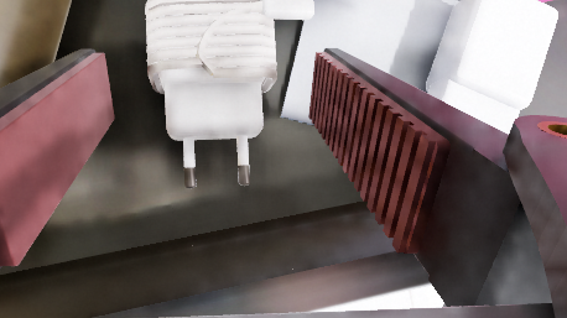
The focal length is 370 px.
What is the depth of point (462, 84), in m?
0.13
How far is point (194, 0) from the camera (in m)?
0.12
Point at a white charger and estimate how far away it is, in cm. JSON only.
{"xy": [201, 46], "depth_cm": 11.4}
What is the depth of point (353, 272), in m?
0.09
